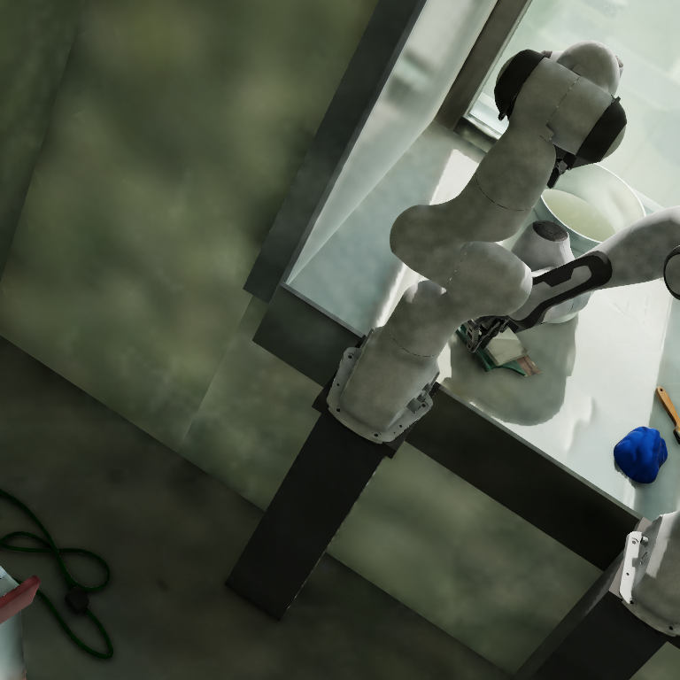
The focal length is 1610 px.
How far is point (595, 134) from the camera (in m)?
2.477
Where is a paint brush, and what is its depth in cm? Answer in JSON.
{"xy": [674, 416], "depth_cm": 333.5}
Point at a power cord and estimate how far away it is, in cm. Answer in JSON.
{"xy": [73, 597], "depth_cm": 322.1}
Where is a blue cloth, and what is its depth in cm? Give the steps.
Pixel: (642, 463)
Edge pixels: (625, 435), (658, 469)
Size in the image = sqrt((658 - 625)**2 + (469 - 435)**2) = 47 px
Physical size ~ 9.3 cm
Depth = focal length * physical size / size in the image = 1610 * 9.3 / 47 = 318.6 cm
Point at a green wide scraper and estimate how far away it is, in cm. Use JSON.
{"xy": [526, 363], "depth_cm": 329.1}
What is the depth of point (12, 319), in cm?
356.1
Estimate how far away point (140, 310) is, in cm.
336.3
